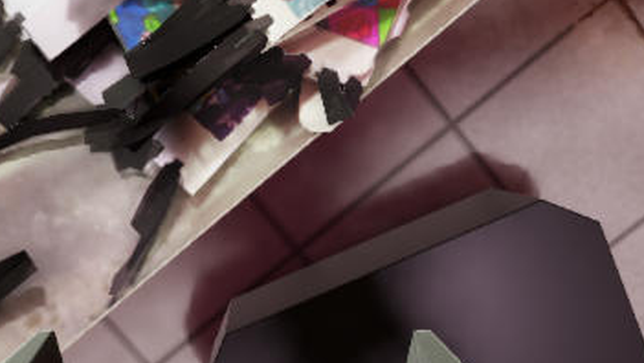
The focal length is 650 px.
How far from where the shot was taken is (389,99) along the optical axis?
1153 mm

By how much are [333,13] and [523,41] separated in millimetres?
912

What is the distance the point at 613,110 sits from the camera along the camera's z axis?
119.2 centimetres

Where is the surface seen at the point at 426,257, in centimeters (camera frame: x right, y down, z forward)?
(14.2, 10.9, 93.2)

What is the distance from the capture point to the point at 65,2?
0.31 metres

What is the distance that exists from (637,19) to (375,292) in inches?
26.45

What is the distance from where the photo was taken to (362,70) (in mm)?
335

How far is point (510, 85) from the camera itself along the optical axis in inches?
46.13

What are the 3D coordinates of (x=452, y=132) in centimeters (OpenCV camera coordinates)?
(21.9, -8.1, 116.8)

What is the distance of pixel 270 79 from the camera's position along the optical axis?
32.9 cm

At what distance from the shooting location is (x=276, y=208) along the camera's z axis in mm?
1147

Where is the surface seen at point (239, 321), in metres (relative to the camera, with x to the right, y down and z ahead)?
(-0.125, 0.209, 0.951)

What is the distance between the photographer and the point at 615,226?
1.21 meters

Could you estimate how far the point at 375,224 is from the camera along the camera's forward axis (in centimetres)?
116.5
